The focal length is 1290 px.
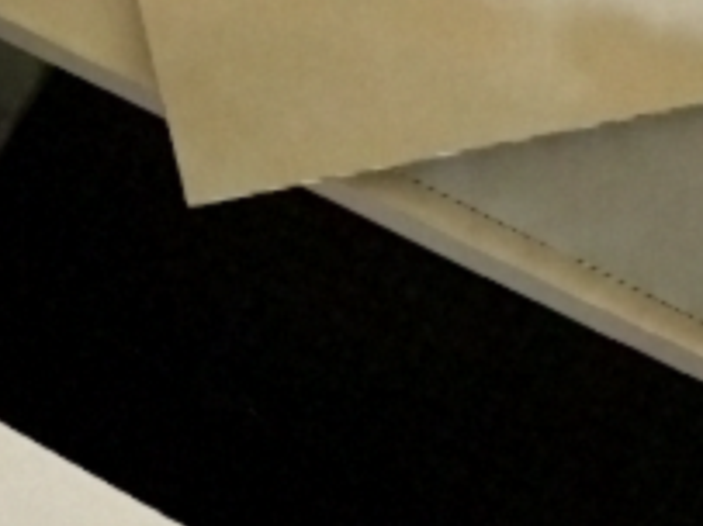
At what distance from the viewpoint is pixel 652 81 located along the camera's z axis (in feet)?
0.774

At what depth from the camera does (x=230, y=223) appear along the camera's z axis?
1.240m

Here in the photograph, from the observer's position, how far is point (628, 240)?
232 mm

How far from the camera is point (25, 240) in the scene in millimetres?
1265

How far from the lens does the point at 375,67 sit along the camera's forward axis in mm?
245

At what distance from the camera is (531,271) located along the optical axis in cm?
23.6

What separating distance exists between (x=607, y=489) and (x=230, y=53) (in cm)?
93.7

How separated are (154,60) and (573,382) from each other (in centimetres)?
94.1

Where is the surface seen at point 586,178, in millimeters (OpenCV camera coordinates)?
(44, -16, 236)

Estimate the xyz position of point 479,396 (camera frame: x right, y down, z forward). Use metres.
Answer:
(0.115, 0.118, 1.161)

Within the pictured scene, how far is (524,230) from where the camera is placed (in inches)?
9.26

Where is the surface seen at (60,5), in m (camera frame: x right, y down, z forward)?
(-0.060, -0.053, 0.265)

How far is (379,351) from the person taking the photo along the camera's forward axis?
1185 mm

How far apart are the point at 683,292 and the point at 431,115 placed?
2.23 inches

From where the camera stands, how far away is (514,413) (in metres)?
1.153
